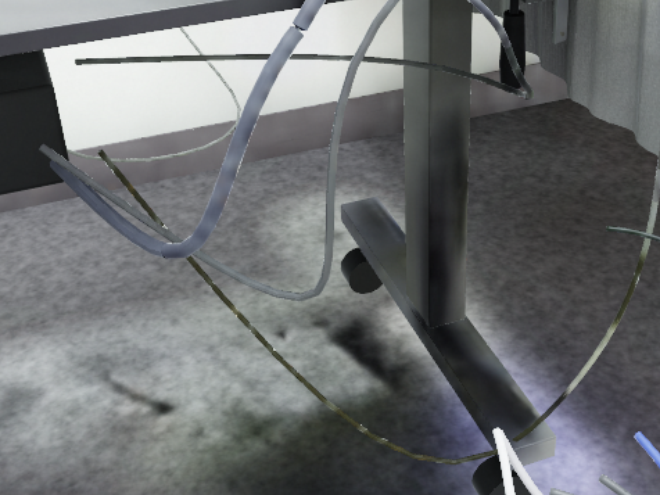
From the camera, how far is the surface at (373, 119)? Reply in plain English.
Around 2.05m.

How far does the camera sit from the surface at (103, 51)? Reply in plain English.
Roughly 1.81m from the viewpoint.

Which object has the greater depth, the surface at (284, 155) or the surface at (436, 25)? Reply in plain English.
Probably the surface at (284, 155).

